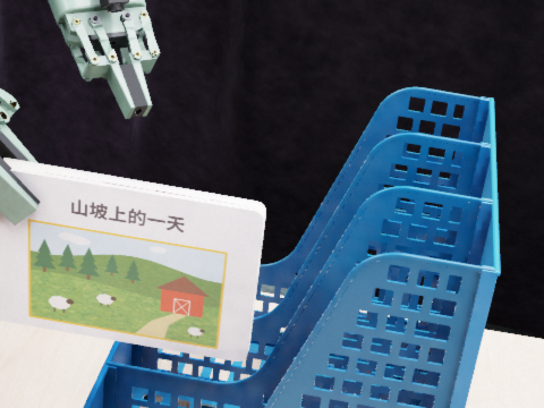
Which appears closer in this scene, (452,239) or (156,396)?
(452,239)

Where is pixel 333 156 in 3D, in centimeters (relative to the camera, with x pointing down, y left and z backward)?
(-8.8, -11.5, -204.9)

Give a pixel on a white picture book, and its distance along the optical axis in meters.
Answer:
(152, 281), 0.750 meters

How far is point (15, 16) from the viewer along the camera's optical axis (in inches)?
93.86

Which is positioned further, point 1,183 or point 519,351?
point 519,351

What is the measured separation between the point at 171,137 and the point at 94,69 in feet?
3.676

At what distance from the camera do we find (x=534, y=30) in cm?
183.7

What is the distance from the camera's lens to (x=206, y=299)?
0.751m

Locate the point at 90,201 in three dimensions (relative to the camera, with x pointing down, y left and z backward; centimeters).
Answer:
(-0.2, 12.0, -72.4)

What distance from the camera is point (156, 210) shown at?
0.720 metres

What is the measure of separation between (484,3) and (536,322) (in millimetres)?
646

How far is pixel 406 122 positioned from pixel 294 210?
0.960ft

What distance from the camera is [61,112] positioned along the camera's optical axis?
2.422 meters

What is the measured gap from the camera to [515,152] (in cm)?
194.7

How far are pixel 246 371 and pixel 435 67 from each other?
1.124m

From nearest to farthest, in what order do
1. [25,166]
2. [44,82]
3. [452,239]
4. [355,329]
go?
[355,329] < [25,166] < [452,239] < [44,82]

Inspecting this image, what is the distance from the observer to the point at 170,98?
218.2 cm

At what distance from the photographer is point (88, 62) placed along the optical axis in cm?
109.0
